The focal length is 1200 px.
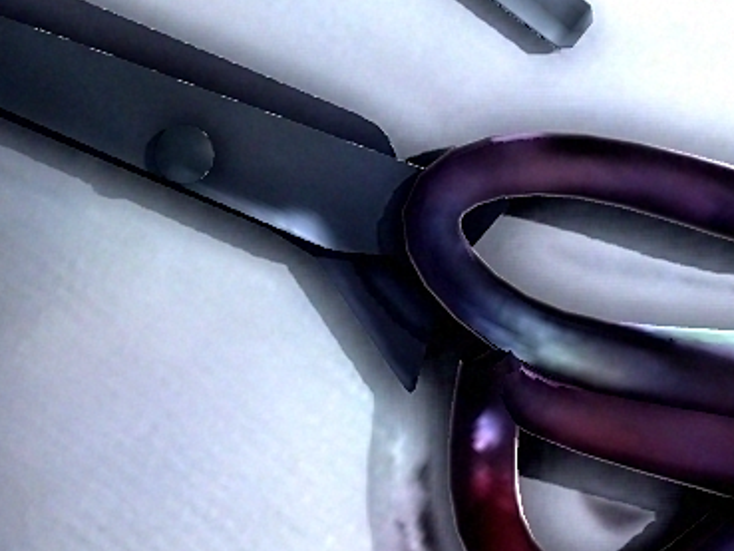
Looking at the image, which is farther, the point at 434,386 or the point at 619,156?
the point at 434,386

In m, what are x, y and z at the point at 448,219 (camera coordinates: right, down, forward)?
(0.016, -0.011, 0.239)

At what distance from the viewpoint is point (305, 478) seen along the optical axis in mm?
262

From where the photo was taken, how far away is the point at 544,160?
0.236m

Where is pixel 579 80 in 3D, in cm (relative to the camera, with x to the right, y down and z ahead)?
(4.4, -4.0, 24.9)

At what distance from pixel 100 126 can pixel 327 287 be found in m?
0.058

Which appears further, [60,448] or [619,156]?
[60,448]

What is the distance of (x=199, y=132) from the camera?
242 mm

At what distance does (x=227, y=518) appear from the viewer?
264mm

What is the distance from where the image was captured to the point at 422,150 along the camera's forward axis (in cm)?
25.2

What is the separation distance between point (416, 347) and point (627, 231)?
0.164ft

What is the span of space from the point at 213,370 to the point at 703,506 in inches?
4.24

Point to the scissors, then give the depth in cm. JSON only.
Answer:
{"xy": [703, 400], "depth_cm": 24.2}

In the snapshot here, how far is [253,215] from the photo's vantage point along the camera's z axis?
0.806ft

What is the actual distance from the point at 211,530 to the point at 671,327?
107mm

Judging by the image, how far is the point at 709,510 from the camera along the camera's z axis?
0.856 ft

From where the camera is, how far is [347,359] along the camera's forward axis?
25.8 cm
